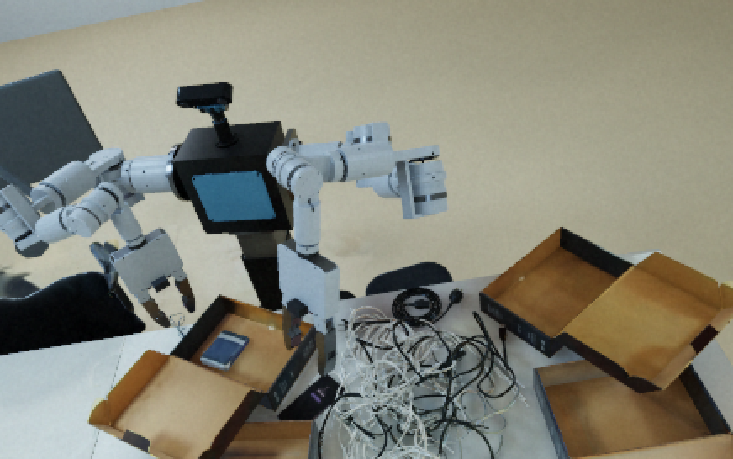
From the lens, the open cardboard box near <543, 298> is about 1.71 metres away.
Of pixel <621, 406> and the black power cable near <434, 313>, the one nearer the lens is pixel <621, 406>.
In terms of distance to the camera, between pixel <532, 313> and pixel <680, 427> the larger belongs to pixel <532, 313>.
